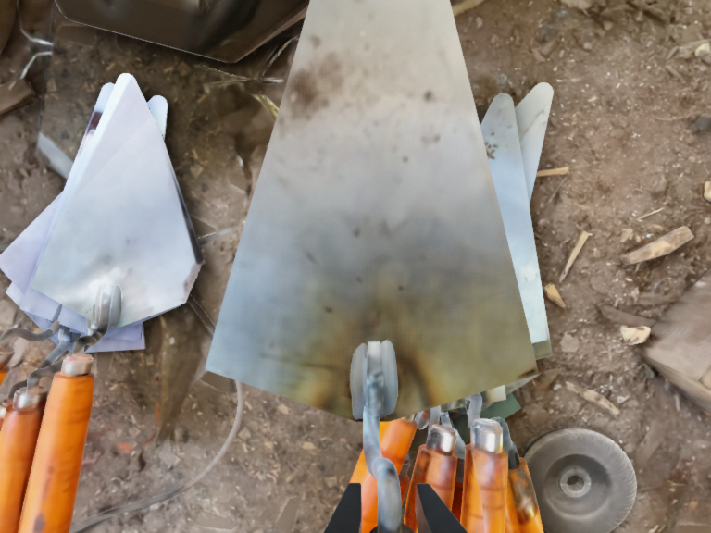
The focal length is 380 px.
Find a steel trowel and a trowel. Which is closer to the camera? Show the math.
Steel trowel: at (352, 294), depth ≈ 14.8 cm
Trowel: at (130, 191), depth ≈ 30.5 cm
Depths: 14.8 < 30.5
Closer to the camera: steel trowel
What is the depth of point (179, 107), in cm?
31.1
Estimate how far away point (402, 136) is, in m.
0.13
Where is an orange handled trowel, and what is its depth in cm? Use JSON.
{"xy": [529, 114], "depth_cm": 27.5}
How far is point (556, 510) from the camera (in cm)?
32.1
